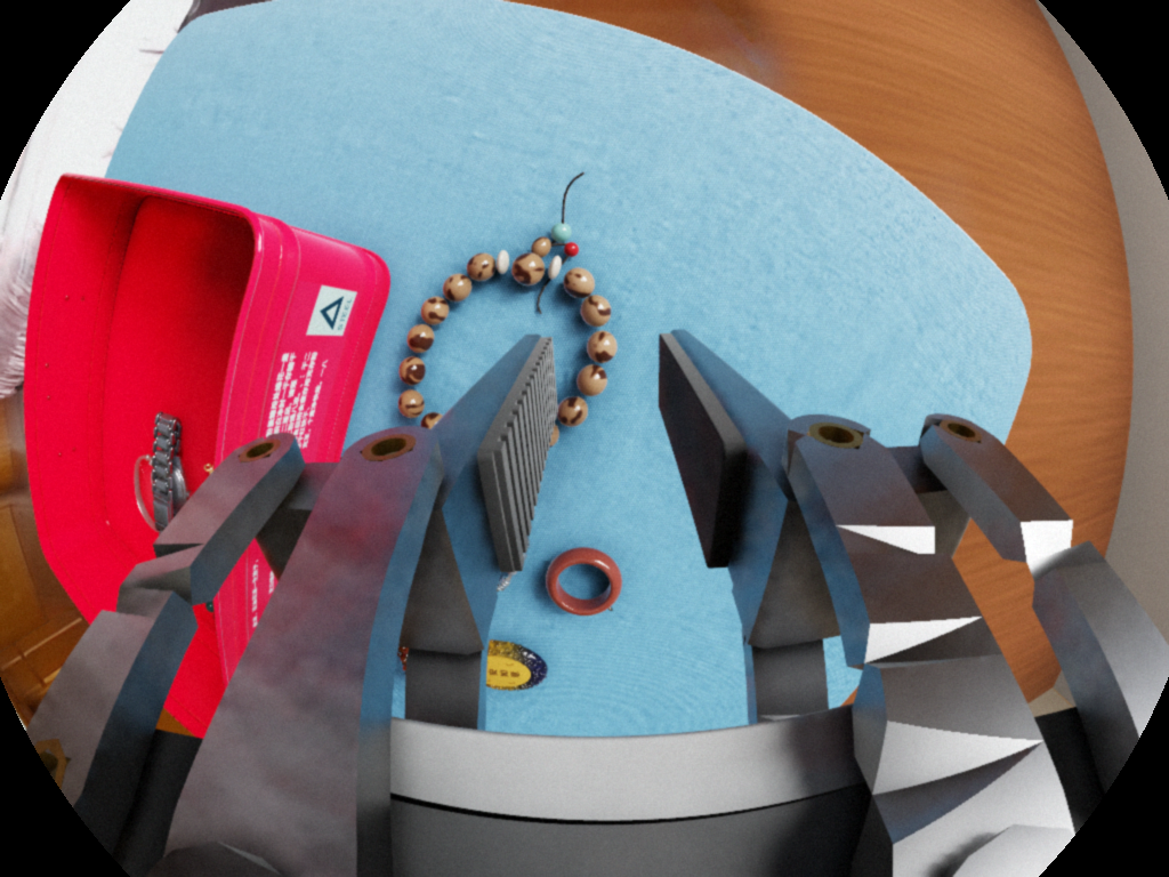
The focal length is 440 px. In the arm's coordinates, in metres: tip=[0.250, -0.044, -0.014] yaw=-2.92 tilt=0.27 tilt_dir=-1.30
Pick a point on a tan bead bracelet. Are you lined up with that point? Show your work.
Tan bead bracelet: at (529, 270)
Spot straight below the gripper: (608, 369)
Error right in the picture ~ -0.024 m
Error up in the picture ~ 0.033 m
Picture right, in the arm's axes = (cos(yaw), sin(yaw)) = (cos(-2.92), sin(-2.92)) = (-0.976, -0.220)
Picture up, in the arm's axes = (-sin(yaw), cos(yaw)) = (0.220, -0.976)
Move = error right * picture right + error up * picture up = -0.024 * (-0.976, -0.220) + 0.033 * (0.220, -0.976) = (0.031, -0.027) m
New position = tip + move = (0.250, -0.044) + (0.031, -0.027) = (0.281, -0.071) m
Distance to move = sqrt(0.031**2 + (-0.027)**2) = 0.041 m
Lined up (within 0.02 m)? 0.041 >= 0.02, so no
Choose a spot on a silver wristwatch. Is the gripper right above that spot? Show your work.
Silver wristwatch: at (167, 480)
Spot straight below the gripper: (608, 369)
Error right in the picture ~ -0.234 m
Error up in the picture ~ -0.037 m
Picture right, in the arm's axes = (cos(yaw), sin(yaw)) = (cos(-2.92), sin(-2.92)) = (-0.976, -0.220)
Picture up, in the arm's axes = (-sin(yaw), cos(yaw)) = (0.220, -0.976)
Move = error right * picture right + error up * picture up = -0.234 * (-0.976, -0.220) + (-0.037) * (0.220, -0.976) = (0.220, 0.088) m
New position = tip + move = (0.250, -0.044) + (0.220, 0.088) = (0.470, 0.044) m
Distance to move = sqrt(0.220**2 + 0.088**2) = 0.237 m
Lined up (within 0.02 m)? 0.237 >= 0.02, so no
